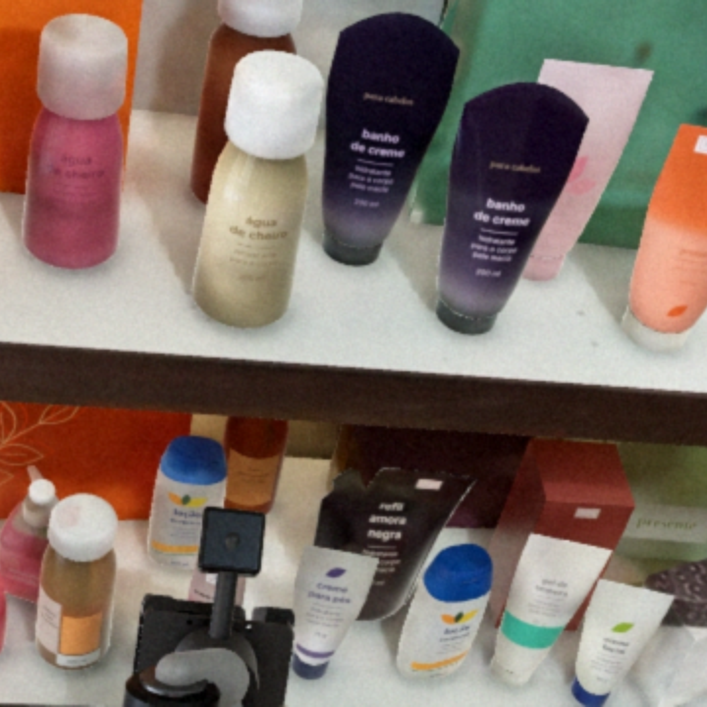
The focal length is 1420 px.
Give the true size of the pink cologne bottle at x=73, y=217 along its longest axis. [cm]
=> I'd put the pink cologne bottle at x=73, y=217 at 16.6 centimeters.
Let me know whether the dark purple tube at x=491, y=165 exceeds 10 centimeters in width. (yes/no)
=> no
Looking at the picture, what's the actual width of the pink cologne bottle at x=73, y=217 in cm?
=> Maybe 5.7 centimeters.
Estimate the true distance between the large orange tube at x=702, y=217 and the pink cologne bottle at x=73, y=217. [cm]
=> Close to 40.4 centimeters.
